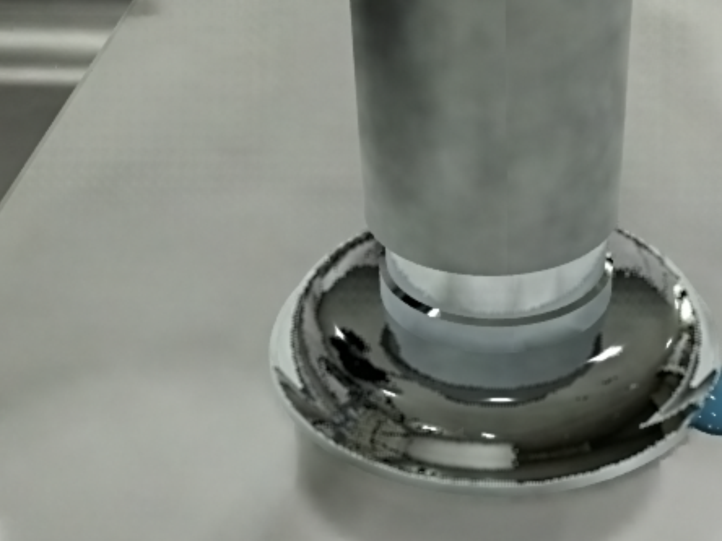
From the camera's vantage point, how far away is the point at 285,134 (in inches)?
9.49

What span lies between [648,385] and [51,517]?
64 millimetres

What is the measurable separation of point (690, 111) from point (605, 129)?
78 mm

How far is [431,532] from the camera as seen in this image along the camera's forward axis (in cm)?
16.8

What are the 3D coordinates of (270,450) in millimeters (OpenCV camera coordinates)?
(-10, 20, 180)

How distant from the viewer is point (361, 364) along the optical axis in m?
0.179

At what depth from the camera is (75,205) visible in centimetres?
22.6

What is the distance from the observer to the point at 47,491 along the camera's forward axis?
0.176 metres

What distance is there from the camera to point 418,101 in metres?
0.164

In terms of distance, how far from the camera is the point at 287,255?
0.700 ft

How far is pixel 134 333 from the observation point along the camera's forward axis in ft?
0.656

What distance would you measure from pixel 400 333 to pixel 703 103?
85 mm

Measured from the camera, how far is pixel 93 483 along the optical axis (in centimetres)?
17.7

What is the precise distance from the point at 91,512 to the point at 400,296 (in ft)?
0.131

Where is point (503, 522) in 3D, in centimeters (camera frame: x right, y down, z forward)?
(1.5, 2.6, 16.9)

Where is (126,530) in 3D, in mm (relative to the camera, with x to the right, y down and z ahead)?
(-24, 27, 171)
